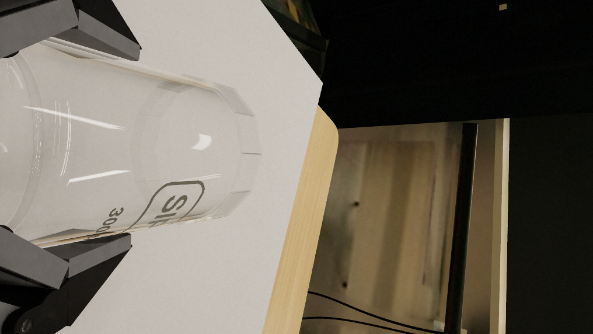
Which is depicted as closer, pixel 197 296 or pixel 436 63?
pixel 197 296

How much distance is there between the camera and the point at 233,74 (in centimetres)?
30.2

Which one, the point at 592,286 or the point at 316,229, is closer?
the point at 316,229

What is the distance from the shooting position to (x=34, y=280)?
10.0 centimetres

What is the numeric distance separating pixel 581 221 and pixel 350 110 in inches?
31.80

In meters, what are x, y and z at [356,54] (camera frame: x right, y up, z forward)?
(0.237, 0.443, 1.401)

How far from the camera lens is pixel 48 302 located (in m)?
0.105

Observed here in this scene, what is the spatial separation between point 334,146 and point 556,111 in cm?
76.6

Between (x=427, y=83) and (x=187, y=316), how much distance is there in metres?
1.097

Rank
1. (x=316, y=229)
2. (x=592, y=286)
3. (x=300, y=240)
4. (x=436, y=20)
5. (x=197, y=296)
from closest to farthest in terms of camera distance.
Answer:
(x=197, y=296)
(x=300, y=240)
(x=316, y=229)
(x=592, y=286)
(x=436, y=20)

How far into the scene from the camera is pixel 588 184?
1.139 meters

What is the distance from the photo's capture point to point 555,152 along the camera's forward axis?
121.3cm

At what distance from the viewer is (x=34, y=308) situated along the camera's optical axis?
100 millimetres

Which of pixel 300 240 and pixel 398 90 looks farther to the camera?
pixel 398 90

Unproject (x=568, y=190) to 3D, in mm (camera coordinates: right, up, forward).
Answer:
(886, -75, 1162)

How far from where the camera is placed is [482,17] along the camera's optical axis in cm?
117.3

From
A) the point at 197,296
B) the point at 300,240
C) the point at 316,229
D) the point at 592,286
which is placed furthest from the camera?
the point at 592,286

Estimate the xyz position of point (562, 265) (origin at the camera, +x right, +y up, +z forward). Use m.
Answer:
(0.828, -0.308, 1.113)

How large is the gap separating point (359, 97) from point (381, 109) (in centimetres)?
9.6

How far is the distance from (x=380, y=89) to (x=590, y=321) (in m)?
0.934

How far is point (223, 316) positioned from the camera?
293 mm

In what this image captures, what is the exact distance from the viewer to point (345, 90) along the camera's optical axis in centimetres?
133.8

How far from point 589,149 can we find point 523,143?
7.18 inches
